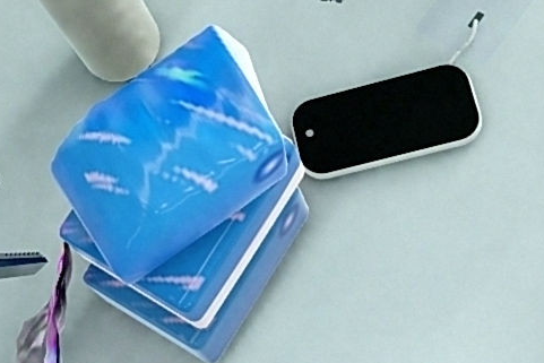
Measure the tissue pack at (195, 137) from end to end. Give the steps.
True size: about 13.5 cm
Edges: (79, 218), (262, 91)
Size in the image = sqrt((262 - 79)^2 + (218 - 91)^2) = 223 px
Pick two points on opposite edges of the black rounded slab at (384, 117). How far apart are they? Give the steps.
True size: about 6.0 cm
Edges: (376, 82), (396, 161)
Size in the image = sqrt((396 - 376)^2 + (161 - 82)^2) = 81 px
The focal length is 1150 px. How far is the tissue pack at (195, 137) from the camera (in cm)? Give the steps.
Depth = focal length * true size / size in the image = 1150 * 13.5 / 223 = 69.6 cm
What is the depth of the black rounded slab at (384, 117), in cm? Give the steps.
Depth = focal length * true size / size in the image = 1150 * 6.0 / 81 = 85.2 cm
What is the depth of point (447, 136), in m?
0.789
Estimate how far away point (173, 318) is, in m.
0.756
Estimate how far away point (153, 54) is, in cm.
88.4
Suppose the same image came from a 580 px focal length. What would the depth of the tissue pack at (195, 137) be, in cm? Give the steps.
Depth = focal length * true size / size in the image = 580 * 13.5 / 223 = 35.1 cm
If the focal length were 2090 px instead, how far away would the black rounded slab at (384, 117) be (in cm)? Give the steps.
Depth = focal length * true size / size in the image = 2090 * 6.0 / 81 = 154.8 cm
